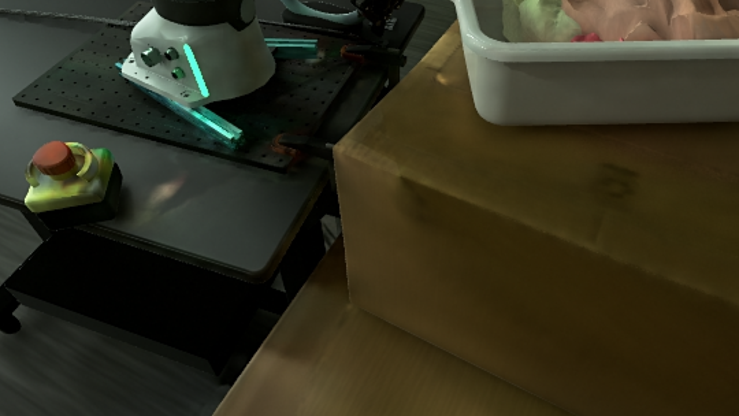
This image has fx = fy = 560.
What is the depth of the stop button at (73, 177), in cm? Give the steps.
Real size ≈ 10.0 cm
Edges: (73, 142), (73, 227)
Apparent size = 227 - 142 = 85 px
Depth = focal length * real size / apparent size = 560 * 10.0 / 85 = 65.9 cm
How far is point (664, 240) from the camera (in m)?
0.417
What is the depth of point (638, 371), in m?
0.475
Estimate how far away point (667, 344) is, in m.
0.435
